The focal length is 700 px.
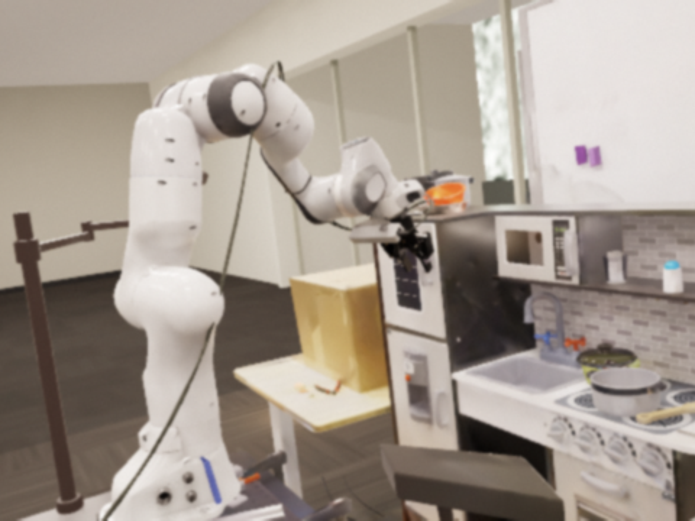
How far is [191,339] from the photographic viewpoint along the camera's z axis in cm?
105.0

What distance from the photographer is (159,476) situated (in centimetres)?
108.6

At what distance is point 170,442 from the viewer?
1.098m

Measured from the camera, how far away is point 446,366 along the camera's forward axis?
65.69 inches

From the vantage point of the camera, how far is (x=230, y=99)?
1.092 metres

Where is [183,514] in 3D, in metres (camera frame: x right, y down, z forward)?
(-0.254, 0.393, 1.095)

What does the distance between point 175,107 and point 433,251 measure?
2.294ft

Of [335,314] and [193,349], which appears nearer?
[193,349]

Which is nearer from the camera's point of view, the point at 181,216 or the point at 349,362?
the point at 181,216

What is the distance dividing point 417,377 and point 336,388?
0.480m

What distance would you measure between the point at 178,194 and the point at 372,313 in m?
1.128

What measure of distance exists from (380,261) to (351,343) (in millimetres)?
359

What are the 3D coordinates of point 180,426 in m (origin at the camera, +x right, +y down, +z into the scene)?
(-0.260, 0.259, 1.103)

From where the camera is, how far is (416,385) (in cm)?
185.2

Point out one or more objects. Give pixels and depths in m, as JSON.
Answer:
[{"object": "faucet", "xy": [539, 294], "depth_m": 1.626}, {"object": "microwave", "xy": [535, 239], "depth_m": 1.589}, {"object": "grey pot", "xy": [639, 388], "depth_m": 1.246}]

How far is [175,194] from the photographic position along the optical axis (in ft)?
3.539

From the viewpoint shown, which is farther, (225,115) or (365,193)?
(365,193)

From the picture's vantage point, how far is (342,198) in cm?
142.8
